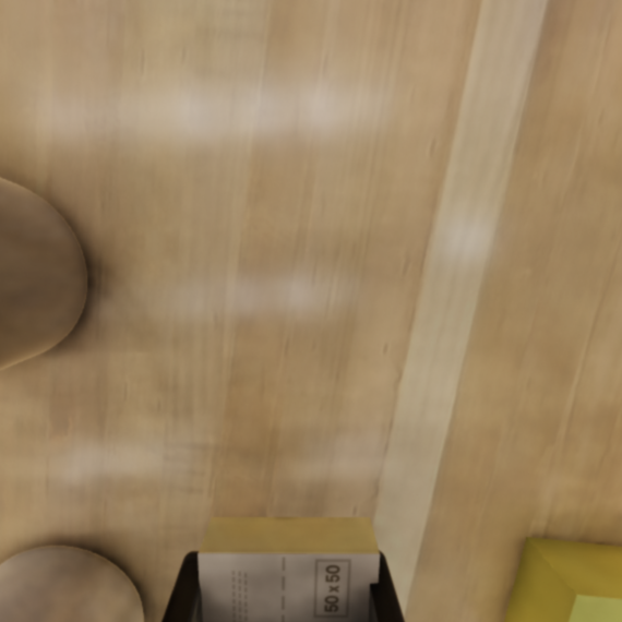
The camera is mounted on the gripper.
What's the distance from my viewpoint to the spot at pixel x=500, y=582? Give it in inches. Answer: 6.0 in.
Any idea how far the spot at pixel x=34, y=151 is from the spot at pixel x=141, y=515? Give it in inches. Answer: 6.5 in.
Depth to the spot at pixel x=467, y=609, please. Give it in inches. Answer: 6.0 in.
is the spot at pixel x=571, y=345 closer than 3 in to the camera Answer: No.
